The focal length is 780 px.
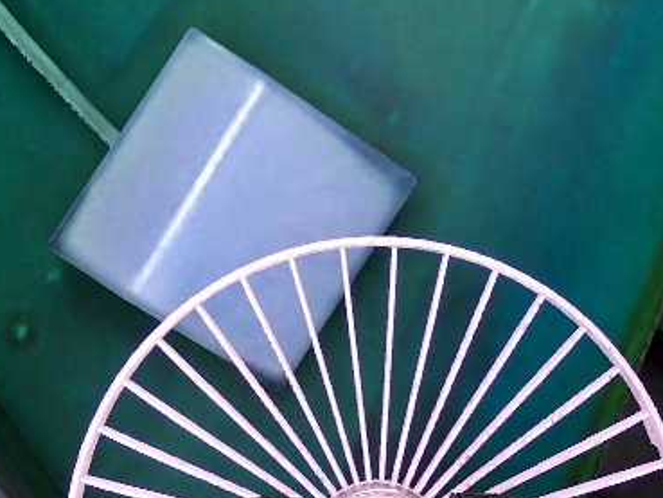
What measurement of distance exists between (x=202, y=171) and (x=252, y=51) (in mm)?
54

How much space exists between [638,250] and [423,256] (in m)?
0.072

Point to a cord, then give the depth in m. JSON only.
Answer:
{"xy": [45, 67], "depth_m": 0.254}

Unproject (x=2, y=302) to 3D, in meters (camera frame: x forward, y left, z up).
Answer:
(0.262, 0.109, -0.018)

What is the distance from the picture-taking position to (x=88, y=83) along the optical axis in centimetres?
26.2

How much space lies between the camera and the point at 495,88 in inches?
10.18

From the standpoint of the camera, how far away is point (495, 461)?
17.5 cm

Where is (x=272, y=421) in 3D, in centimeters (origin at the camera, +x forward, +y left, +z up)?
(26.0, 2.0, -5.7)

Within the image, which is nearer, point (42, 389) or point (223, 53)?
point (223, 53)

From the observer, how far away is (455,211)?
0.259 metres

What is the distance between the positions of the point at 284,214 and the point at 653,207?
123mm

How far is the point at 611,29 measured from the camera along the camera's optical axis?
258 millimetres

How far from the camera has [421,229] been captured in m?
0.259

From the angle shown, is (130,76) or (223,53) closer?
(223,53)

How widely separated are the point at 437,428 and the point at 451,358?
0.077 ft

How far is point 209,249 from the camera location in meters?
0.233

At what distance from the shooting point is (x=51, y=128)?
0.860ft
